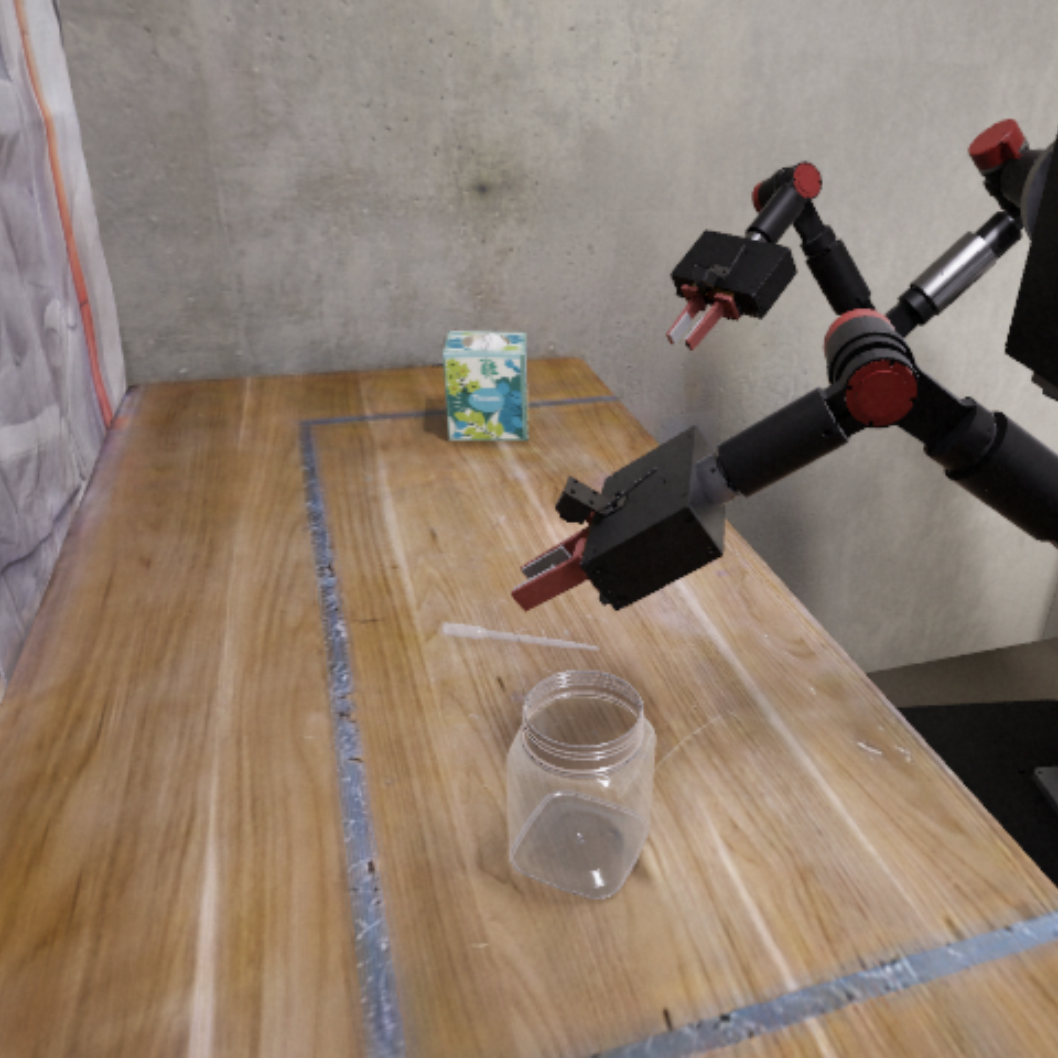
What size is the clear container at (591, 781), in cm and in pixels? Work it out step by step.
True size ~ 15.0 cm
Edge pixels: (571, 892), (587, 670)
Apparent size = sqrt((587 - 571)**2 + (892 - 670)**2) = 223 px
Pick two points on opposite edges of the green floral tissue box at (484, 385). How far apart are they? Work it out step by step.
True size ~ 11.2 cm
Edge pixels: (445, 385), (526, 385)
Apparent size = 526 - 445 = 81 px
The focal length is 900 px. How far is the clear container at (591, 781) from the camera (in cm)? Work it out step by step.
Depth = focal length * true size / apparent size = 900 * 15.0 / 223 = 60.5 cm
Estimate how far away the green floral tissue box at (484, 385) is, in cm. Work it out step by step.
Depth = focal length * true size / apparent size = 900 * 11.2 / 81 = 124.4 cm
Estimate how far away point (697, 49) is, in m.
1.491
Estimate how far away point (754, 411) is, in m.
1.838
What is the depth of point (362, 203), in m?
1.428
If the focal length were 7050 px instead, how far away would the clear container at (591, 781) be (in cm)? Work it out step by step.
Depth = focal length * true size / apparent size = 7050 * 15.0 / 223 = 474.2 cm
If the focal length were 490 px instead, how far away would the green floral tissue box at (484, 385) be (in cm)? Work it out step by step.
Depth = focal length * true size / apparent size = 490 * 11.2 / 81 = 67.8 cm
